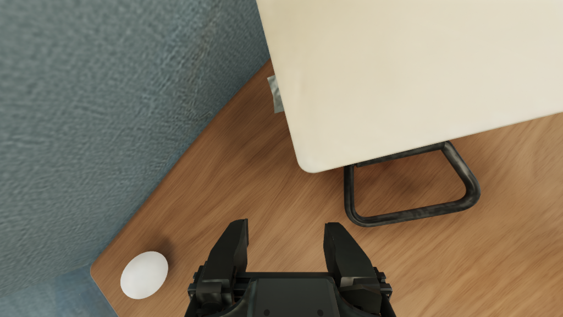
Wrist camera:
> Tell me how far into the scene the spot at (108,271) sits, measured from the camera. Answer in a sentence.
From where the picture was taken, the spot at (108,271) is about 262mm away.
> Depth to the drawer @ (458,162), please. Answer in a sentence.
Along the camera's viewing axis, the drawer @ (458,162) is 154mm out.
> What depth does the camera see the white egg @ (144,285) at? Answer in a sentence.
The white egg @ (144,285) appears at a camera distance of 209mm.
> Tell me the distance from the camera to the spot at (303,123). Answer in a sentence.
Looking through the camera, the spot at (303,123) is about 123mm away.
> The spot at (117,312) — depth? Answer in a sentence.
The camera is separated from the spot at (117,312) by 255mm.
> I want to know how far the spot at (263,63) is from the camera. Answer in a sentence.
The spot at (263,63) appears at a camera distance of 263mm.
